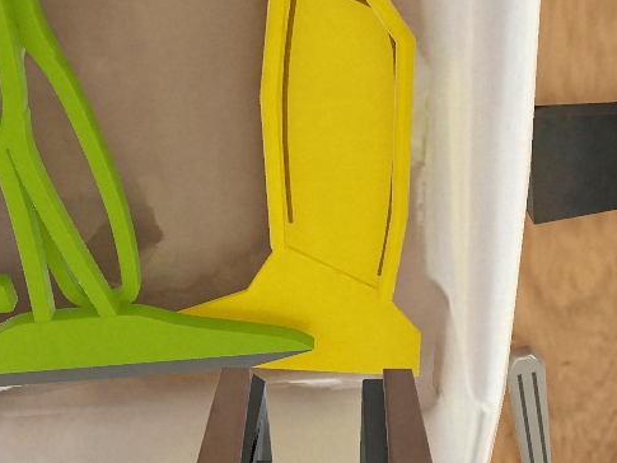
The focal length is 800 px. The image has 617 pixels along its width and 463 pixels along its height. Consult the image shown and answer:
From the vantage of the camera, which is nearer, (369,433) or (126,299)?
(369,433)

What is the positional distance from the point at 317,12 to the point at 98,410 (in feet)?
0.662

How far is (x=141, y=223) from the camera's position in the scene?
0.292 meters

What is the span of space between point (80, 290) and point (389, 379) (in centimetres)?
21.5

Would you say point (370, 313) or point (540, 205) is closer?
point (540, 205)

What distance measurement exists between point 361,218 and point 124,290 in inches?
3.69

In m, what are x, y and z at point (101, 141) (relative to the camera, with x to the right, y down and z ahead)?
(-0.068, -0.030, 0.266)

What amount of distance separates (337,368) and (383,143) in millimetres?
109

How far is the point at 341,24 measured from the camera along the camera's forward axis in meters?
0.242

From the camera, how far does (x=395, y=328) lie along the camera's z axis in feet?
1.045

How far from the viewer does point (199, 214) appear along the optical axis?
0.289 meters

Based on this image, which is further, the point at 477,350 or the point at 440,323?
the point at 440,323

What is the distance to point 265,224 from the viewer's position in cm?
29.1

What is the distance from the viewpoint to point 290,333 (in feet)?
1.014

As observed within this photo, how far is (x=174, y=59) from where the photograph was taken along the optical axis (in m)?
0.252

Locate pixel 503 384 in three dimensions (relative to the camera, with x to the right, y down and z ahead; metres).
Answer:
(0.064, 0.050, 0.261)

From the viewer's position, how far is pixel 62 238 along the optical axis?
27.9 cm
